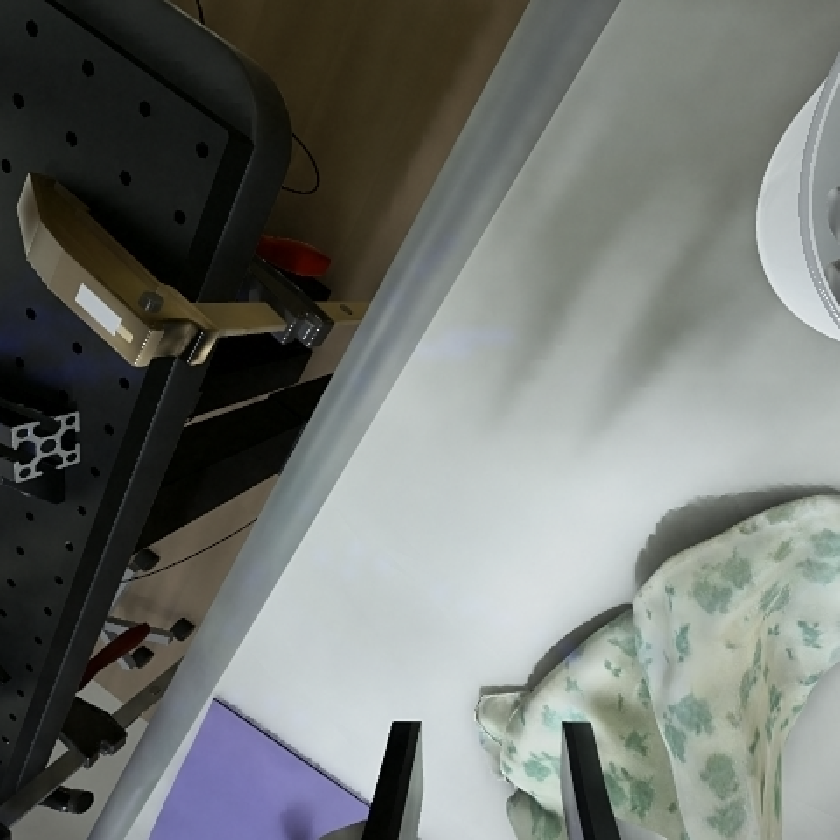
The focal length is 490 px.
fingertip distance (the spot at pixel (798, 601)):
153mm
measured fingertip distance to the spot at pixel (709, 583):
109mm
